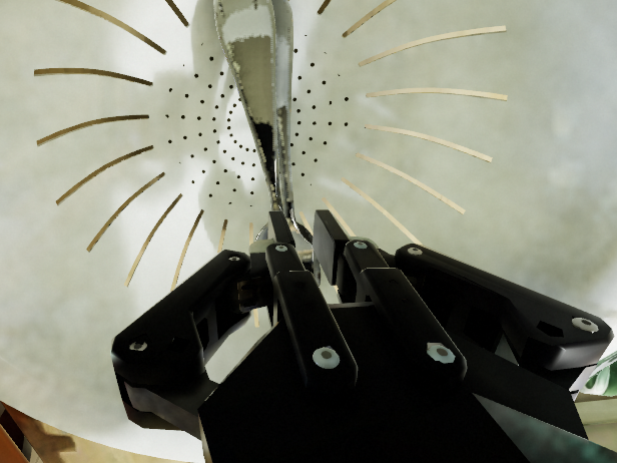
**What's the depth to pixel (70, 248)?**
142 millimetres

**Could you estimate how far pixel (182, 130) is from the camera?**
211 millimetres

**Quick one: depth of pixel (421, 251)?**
135 millimetres

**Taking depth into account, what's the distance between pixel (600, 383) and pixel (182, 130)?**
496 millimetres

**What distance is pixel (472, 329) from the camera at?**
129 millimetres

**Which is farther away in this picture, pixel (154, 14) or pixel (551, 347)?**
Pixel (154, 14)

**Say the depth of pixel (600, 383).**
433 millimetres

